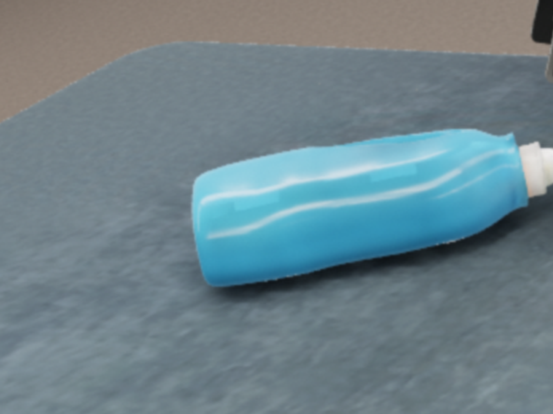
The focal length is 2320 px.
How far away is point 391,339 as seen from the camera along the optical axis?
4.966 ft

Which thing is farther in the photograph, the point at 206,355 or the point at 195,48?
the point at 195,48

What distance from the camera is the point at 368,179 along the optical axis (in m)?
1.61

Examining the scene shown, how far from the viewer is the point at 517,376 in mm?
1427

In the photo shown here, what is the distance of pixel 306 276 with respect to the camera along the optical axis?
1640 millimetres

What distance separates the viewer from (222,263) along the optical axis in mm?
1609

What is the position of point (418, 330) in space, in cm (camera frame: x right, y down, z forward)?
(9.3, 8.1, 151.8)

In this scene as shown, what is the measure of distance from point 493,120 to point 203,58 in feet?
1.33

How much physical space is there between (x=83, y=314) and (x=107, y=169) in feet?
0.96

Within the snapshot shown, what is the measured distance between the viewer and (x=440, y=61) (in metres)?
2.00

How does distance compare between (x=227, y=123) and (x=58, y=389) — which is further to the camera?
(x=227, y=123)

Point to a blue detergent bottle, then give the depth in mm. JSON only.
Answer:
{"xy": [270, 210], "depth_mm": 1603}

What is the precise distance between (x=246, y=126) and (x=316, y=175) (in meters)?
0.34

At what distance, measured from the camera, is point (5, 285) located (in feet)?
5.74

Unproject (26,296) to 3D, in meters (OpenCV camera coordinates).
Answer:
(-0.186, 0.067, 1.719)

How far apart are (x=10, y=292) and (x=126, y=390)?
0.23m

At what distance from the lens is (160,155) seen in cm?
194.1
